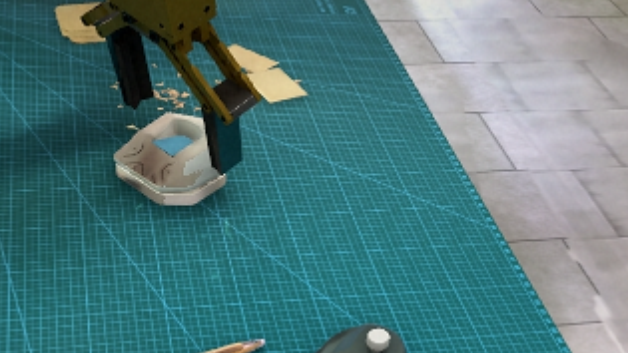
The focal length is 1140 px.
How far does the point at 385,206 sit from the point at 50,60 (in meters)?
0.36

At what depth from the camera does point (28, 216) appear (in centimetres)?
83.1

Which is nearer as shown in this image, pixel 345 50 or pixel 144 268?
pixel 144 268

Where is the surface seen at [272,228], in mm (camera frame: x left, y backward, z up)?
(31, -843, -38)

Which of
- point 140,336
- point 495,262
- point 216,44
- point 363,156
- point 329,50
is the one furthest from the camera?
point 329,50

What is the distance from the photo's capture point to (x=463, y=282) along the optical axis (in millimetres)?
808

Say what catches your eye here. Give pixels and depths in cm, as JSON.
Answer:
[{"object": "white corner punch", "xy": [178, 142], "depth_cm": 88.0}, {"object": "small tan card", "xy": [274, 90], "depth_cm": 101.6}]

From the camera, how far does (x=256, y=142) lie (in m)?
0.94

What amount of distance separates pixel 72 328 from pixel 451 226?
0.30 m

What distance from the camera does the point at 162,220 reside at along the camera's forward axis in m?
0.84

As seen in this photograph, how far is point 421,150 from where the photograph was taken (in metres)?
0.95

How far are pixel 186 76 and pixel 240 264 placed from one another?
13.7cm

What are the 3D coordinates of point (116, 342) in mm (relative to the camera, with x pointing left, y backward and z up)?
(125, -726, -105)

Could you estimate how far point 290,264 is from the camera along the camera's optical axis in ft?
2.65

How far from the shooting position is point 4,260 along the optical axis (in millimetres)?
786

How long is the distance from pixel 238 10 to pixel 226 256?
0.41 metres

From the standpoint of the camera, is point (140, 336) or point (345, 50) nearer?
point (140, 336)

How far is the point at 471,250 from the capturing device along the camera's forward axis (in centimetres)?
84.1
